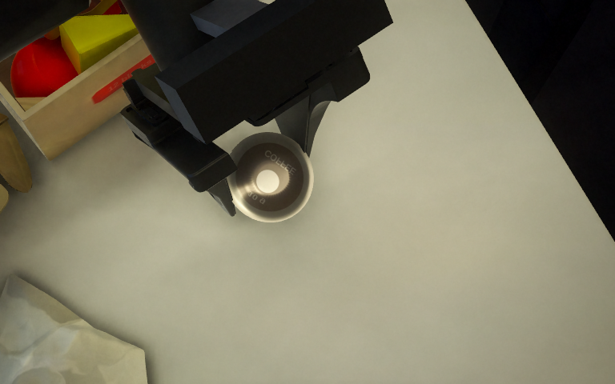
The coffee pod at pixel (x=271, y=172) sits 19.5 in from the camera.
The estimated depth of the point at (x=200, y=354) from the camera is 20.5 in.
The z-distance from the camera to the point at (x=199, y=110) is 13.2 in.
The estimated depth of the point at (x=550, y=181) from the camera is 22.2 in.
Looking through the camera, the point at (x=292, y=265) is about 21.3 in away.
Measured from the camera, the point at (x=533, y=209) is 22.0 in away.
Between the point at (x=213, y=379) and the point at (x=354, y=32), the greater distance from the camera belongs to the point at (x=213, y=379).
